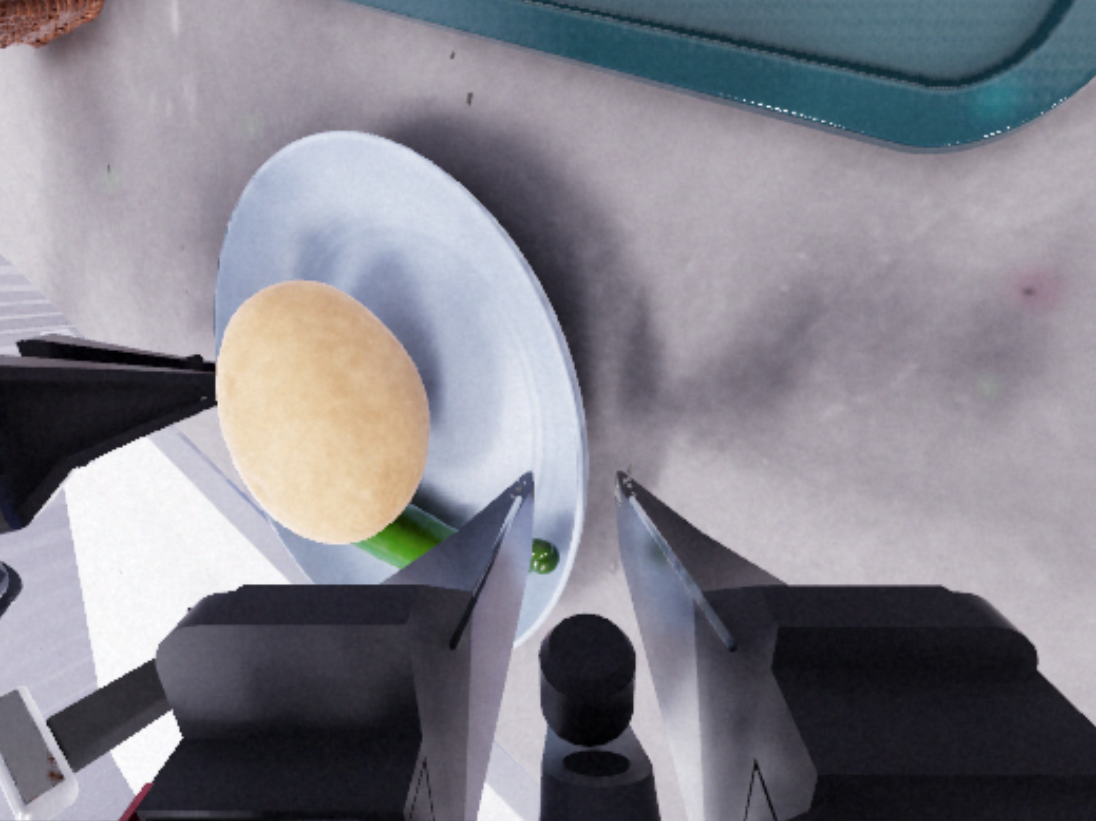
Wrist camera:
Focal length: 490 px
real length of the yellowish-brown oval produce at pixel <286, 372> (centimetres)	8.7
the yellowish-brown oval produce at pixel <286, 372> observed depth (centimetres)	14.4
